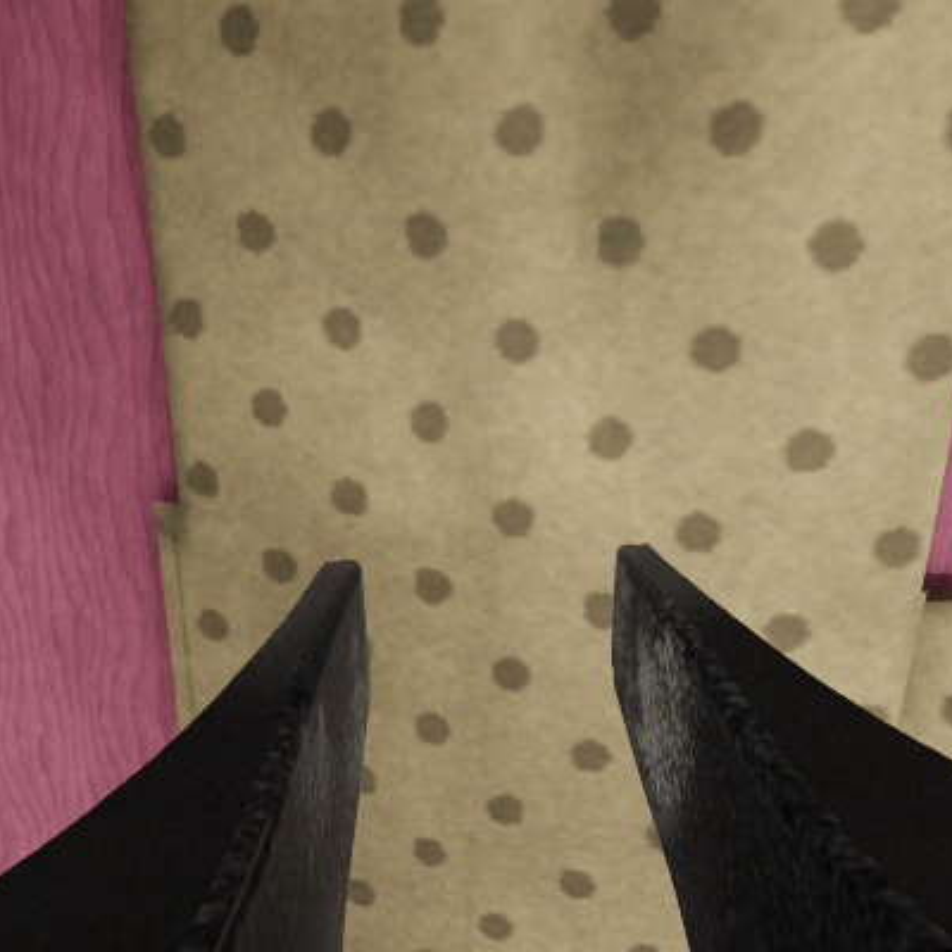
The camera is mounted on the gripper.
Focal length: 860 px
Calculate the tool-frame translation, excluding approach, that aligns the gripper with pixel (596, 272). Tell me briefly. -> It's 2.2 cm to the right and 2.6 cm up.
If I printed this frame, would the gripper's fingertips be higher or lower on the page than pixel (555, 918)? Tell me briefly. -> In the frame, the gripper's fingertips appear higher than pixel (555, 918).
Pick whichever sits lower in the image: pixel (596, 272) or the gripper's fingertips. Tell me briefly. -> The gripper's fingertips are lower in the image.
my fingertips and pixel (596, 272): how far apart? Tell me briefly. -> Pixel (596, 272) is 7.0 cm away.
